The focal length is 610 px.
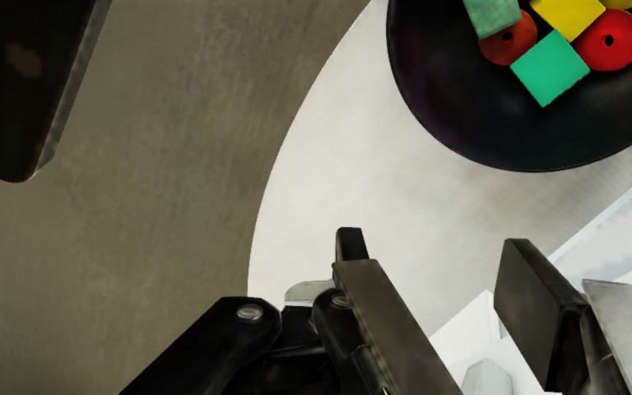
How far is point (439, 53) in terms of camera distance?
389mm

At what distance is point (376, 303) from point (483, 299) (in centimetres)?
34.3

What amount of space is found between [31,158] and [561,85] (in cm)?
31.2

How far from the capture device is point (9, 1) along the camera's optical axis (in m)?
0.302

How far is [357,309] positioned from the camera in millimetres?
101

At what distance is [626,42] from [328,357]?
1.064ft

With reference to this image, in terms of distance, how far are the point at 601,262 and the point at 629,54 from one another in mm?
129

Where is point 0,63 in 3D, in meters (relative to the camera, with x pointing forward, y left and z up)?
(0.321, 0.165, 0.070)

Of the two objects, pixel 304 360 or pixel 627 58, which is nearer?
pixel 304 360

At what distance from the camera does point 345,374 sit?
100 mm

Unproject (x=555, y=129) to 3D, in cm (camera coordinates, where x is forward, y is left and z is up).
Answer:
(38.1, -14.9, 4.2)

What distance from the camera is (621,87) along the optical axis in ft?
1.207

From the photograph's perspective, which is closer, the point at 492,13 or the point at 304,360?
the point at 304,360

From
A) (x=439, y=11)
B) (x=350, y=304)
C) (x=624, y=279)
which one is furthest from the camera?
(x=439, y=11)

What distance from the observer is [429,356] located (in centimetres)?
8.9

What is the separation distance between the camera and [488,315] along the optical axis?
408 mm

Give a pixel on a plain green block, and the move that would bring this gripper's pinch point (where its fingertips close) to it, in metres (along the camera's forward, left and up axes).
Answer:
(560, 69), offset (0.196, -0.114, 0.094)

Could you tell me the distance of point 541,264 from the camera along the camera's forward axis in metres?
0.146
